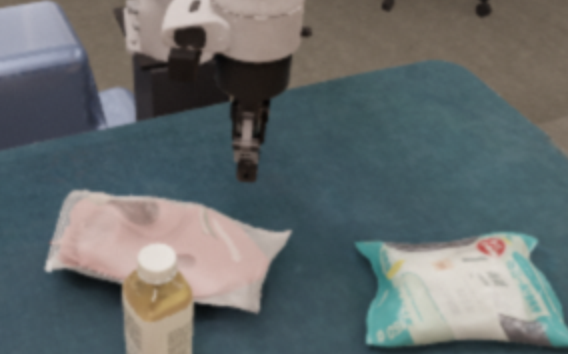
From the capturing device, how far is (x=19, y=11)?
1329mm

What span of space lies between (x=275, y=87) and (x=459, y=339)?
0.36 m

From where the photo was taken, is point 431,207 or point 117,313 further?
point 431,207

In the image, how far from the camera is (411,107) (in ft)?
4.11

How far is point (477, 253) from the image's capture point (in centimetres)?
94.9

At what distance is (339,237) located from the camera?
1012 millimetres

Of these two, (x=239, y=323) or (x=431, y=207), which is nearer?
(x=239, y=323)

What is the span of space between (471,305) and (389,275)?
0.10m

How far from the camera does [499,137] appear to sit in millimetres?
1208

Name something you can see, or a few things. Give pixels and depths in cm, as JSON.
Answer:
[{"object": "translucent zip bag", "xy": [207, 257], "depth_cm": 86.9}]

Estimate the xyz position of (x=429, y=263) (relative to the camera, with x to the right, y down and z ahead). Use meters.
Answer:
(0.171, 0.102, 0.934)

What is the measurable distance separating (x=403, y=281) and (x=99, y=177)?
1.437 feet

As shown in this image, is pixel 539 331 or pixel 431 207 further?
pixel 431 207

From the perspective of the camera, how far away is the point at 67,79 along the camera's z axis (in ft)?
4.14

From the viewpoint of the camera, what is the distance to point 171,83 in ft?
4.26

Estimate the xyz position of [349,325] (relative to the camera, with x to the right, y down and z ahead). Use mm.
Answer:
(74, 171, 902)

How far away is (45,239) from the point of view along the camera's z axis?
963 millimetres

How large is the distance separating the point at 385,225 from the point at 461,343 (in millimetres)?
200
